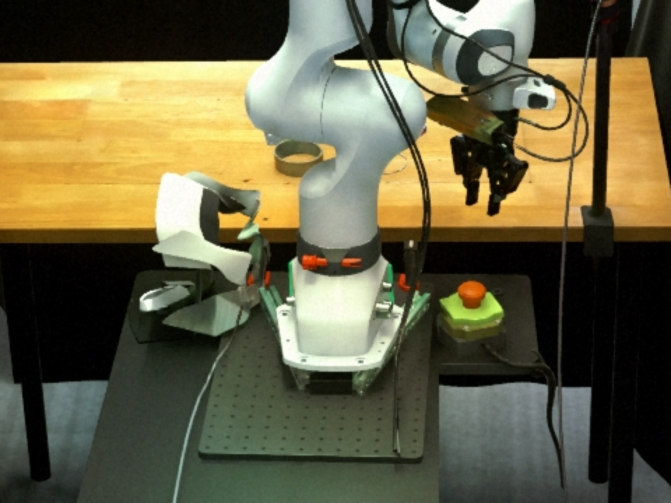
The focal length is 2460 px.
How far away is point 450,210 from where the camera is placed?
152.39 inches

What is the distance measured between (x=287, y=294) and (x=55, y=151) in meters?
0.66

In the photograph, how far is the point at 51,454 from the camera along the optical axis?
481.5 centimetres

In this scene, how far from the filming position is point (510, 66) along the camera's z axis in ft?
11.81

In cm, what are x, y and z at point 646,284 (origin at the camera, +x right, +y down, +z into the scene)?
(56.5, 6.0, 446.8)

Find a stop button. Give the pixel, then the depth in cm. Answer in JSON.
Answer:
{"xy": [464, 323], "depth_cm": 351.5}

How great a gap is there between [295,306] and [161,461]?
0.978 ft

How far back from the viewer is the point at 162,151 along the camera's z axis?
4.06 metres

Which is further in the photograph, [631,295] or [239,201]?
[631,295]

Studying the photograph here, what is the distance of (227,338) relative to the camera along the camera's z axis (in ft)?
11.69

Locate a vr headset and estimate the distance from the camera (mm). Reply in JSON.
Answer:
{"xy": [199, 248], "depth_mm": 3455}

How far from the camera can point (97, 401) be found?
497.4 cm

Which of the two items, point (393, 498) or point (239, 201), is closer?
point (393, 498)

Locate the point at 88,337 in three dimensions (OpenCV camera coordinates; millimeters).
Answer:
(-501, 175, 4980)

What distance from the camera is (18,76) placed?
14.181ft

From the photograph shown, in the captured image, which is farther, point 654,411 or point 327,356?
point 654,411

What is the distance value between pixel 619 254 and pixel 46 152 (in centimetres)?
96.0

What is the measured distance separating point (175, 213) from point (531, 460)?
149.7 cm

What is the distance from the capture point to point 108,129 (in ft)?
13.58
